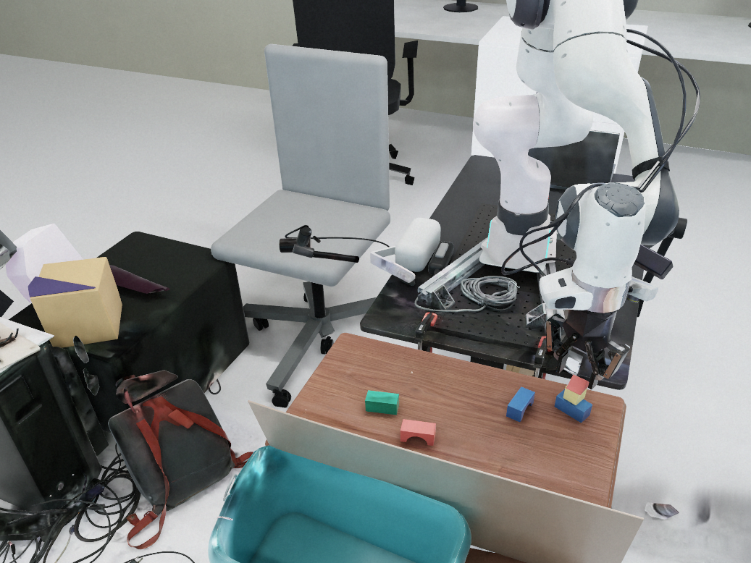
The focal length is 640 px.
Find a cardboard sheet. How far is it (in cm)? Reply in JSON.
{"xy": [494, 505], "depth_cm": 97.3}
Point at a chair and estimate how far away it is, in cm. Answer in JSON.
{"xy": [322, 149], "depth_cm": 235.9}
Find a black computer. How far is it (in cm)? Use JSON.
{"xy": [3, 453], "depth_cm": 178.5}
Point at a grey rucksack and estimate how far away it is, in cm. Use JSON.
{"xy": [184, 441], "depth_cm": 195.2}
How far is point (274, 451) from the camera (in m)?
1.137
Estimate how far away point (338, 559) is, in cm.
113.0
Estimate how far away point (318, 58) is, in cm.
215.1
